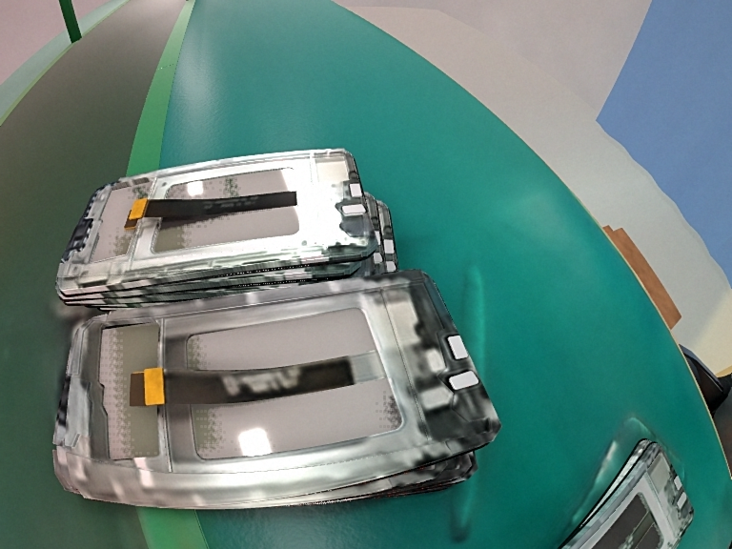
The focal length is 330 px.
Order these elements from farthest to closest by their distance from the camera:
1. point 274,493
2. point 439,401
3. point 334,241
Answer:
1. point 334,241
2. point 439,401
3. point 274,493

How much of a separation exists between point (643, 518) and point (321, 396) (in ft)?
0.600

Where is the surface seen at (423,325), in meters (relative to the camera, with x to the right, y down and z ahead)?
(0.021, 0.018, 0.118)

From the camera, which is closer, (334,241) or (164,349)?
(164,349)

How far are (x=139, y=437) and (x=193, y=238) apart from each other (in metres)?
0.085

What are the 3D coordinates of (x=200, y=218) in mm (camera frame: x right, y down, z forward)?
(-76, -26, 139)

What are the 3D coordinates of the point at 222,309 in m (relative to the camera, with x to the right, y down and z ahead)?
(-0.052, 0.013, 0.113)

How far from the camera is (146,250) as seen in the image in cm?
12.6

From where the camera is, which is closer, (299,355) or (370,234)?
(299,355)

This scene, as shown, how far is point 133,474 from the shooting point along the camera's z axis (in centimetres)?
7.7

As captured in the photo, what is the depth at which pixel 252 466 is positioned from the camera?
0.285 ft

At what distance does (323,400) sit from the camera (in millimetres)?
102

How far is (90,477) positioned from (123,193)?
141 millimetres

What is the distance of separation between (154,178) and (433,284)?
152mm

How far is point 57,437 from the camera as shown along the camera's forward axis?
0.262ft

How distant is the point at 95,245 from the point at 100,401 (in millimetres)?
79

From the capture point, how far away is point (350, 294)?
0.403ft

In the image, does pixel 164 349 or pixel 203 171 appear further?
pixel 203 171

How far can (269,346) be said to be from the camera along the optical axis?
0.362 feet

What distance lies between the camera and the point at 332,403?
4.01 inches

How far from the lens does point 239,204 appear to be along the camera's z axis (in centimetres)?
14.4

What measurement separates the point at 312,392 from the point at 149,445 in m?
0.062

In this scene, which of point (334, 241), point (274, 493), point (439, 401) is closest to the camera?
point (274, 493)
